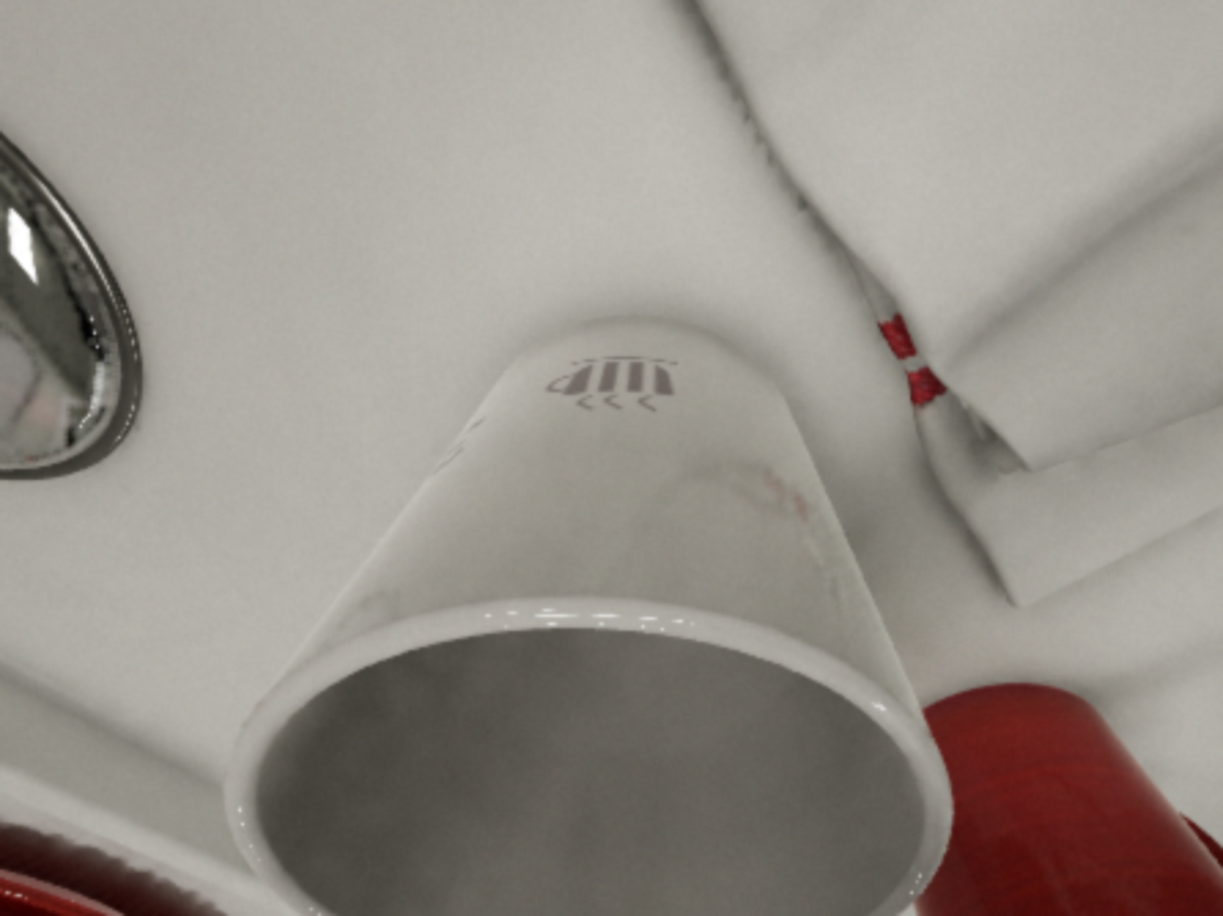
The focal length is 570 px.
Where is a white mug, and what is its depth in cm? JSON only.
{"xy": [615, 654], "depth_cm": 14.3}
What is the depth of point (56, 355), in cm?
12.2
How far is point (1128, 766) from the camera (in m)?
0.165
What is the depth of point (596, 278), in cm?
12.1
